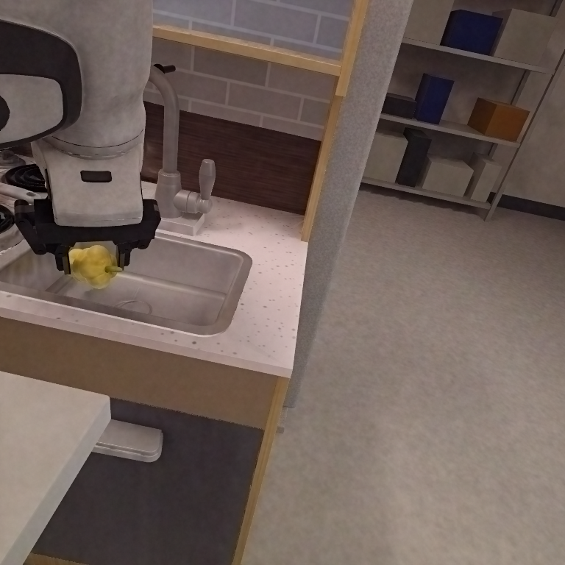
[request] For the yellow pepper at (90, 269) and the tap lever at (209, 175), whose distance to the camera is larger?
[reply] the tap lever
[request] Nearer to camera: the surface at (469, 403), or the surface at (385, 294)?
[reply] the surface at (469, 403)
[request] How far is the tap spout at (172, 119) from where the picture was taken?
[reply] 51.3 cm
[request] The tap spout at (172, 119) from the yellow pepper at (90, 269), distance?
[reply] 21.2 cm
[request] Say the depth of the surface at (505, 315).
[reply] 177.3 cm
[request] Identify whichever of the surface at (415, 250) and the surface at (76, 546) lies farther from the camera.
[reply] the surface at (415, 250)
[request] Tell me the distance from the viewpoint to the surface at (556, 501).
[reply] 102.7 cm
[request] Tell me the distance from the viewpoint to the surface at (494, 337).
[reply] 161.4 cm
